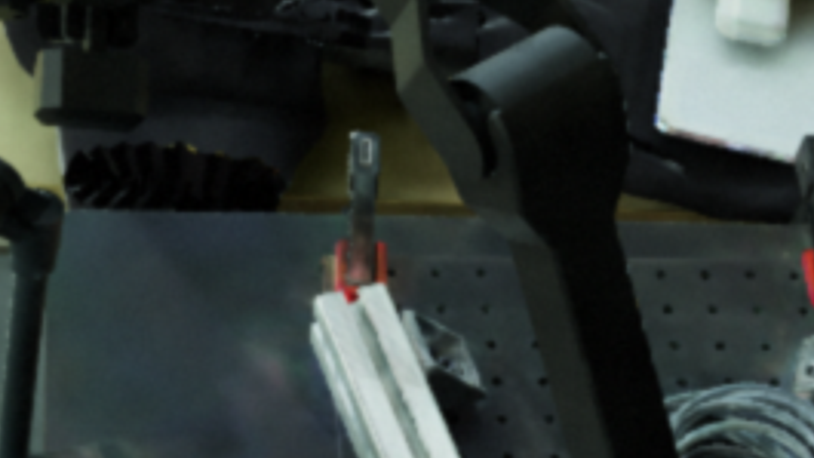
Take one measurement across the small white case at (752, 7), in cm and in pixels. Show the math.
Physical size ≈ 4.4 cm
Edges: (719, 2), (789, 13)
Apparent size = √((789 − 719)² + (13 − 2)²) = 71 px
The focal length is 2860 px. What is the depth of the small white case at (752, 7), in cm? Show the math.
Depth = focal length × physical size ÷ apparent size = 2860 × 4.4 ÷ 71 = 177.2 cm
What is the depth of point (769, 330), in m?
1.587
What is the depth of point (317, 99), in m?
1.723
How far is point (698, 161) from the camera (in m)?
1.727
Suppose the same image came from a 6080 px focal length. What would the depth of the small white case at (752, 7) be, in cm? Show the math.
Depth = focal length × physical size ÷ apparent size = 6080 × 4.4 ÷ 71 = 376.8 cm
